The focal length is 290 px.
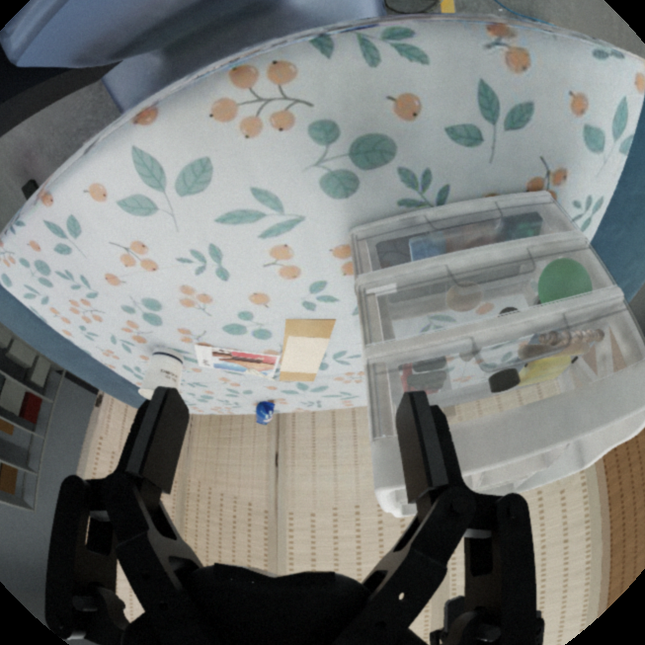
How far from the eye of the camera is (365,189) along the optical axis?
218mm

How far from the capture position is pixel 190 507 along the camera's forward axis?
0.921 meters

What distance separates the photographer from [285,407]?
2.311 ft

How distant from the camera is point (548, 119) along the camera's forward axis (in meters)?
0.142

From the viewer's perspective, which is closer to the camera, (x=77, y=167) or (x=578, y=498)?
(x=77, y=167)

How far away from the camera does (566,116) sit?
13.4 cm

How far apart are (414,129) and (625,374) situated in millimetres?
223

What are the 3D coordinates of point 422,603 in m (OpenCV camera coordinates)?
(0.023, 0.065, 0.042)

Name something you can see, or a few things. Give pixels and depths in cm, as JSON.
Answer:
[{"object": "postcard", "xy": [221, 361], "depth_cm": 47.7}, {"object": "bookmark", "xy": [312, 345], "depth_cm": 42.9}]

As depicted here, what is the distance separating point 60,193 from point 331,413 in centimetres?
88.9

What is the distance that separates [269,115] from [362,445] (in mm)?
877

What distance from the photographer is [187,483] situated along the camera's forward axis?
3.228ft

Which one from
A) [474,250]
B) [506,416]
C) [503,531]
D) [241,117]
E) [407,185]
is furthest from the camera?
[407,185]

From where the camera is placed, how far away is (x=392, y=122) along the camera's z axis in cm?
16.8

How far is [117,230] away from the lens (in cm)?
23.4

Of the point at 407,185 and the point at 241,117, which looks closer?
the point at 241,117

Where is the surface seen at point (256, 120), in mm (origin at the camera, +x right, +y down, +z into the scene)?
(-46, -141, 164)

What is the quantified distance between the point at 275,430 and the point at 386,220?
824 millimetres
